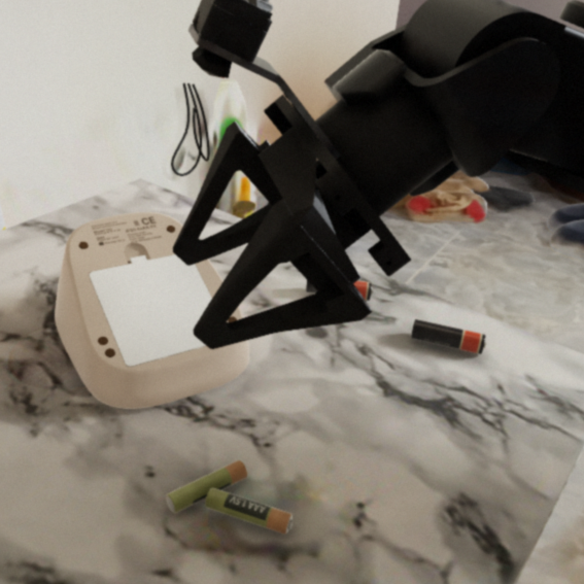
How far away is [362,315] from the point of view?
310 mm

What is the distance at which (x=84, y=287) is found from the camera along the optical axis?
406mm

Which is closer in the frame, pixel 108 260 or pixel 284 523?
pixel 284 523

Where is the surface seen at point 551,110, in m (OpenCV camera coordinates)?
(0.120, -0.084, 0.317)

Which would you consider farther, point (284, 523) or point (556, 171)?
point (556, 171)

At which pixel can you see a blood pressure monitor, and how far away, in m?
(74, 321), 0.404 m

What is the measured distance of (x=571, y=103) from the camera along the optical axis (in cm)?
31.7

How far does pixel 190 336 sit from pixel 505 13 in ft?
0.78

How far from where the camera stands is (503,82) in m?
0.29

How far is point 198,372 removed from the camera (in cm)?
39.9

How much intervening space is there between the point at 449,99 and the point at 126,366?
223mm

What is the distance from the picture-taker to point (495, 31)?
0.946 ft

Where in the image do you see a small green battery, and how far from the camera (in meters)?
[258, 509], 0.323 meters

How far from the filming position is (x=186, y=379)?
1.299 ft

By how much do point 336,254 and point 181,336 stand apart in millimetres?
150

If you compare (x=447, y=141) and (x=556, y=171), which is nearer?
(x=447, y=141)

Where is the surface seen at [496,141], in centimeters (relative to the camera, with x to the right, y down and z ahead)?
(9.2, -6.8, 30.8)

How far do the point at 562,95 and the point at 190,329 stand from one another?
237 mm

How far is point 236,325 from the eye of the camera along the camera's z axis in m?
0.32
